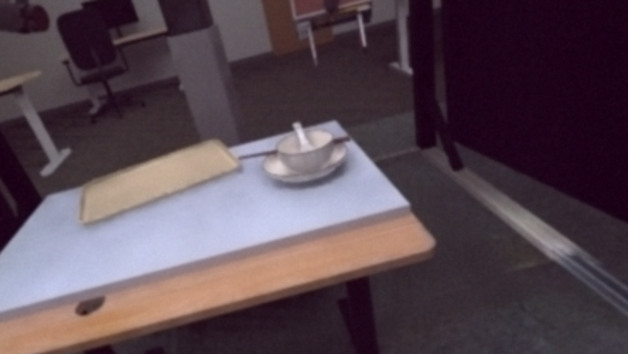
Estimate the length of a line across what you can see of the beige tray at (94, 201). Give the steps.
Real size ≈ 38.8 cm
Edge pixels: (79, 207), (230, 152)
Size in pixels = √((230 - 79)² + (207 - 152)²) = 161 px
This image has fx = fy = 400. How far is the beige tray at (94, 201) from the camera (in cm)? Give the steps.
Depth = focal length × real size / size in pixels = 400 × 38.8 / 161 = 96.4 cm
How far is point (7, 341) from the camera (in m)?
0.62
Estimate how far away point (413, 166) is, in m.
2.07
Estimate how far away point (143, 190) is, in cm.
96.5
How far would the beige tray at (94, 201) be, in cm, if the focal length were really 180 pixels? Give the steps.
Depth = focal length × real size / size in pixels = 180 × 38.8 / 161 = 43.4 cm
